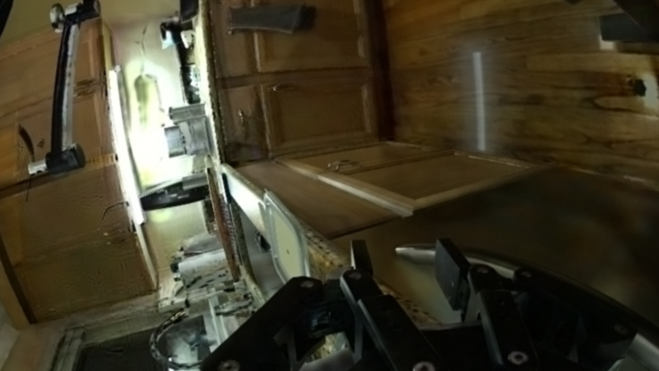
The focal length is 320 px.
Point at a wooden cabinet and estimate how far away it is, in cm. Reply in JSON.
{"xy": [234, 63], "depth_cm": 119.2}
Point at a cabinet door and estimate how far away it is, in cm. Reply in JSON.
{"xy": [335, 105], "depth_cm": 145.3}
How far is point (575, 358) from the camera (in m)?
0.077
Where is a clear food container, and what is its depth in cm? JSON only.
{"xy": [276, 229], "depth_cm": 56.7}
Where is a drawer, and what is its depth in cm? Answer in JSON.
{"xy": [246, 119], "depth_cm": 128.1}
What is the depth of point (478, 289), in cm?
10.7
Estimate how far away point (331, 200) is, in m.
0.681
